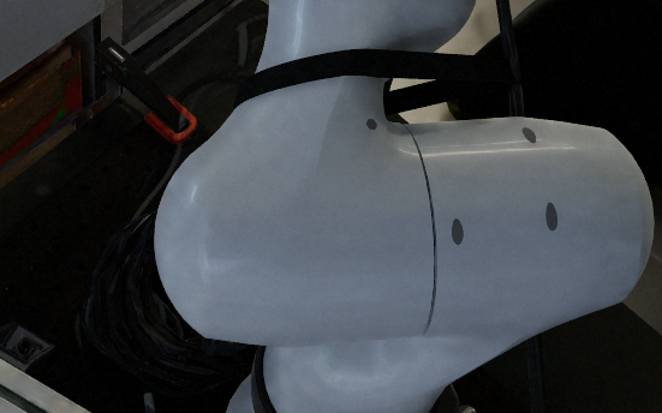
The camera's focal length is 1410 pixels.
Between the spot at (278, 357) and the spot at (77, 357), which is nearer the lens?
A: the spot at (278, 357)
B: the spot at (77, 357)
A
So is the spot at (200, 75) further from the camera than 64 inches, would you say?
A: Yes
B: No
B
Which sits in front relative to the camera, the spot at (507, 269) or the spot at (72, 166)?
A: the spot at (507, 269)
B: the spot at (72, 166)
A
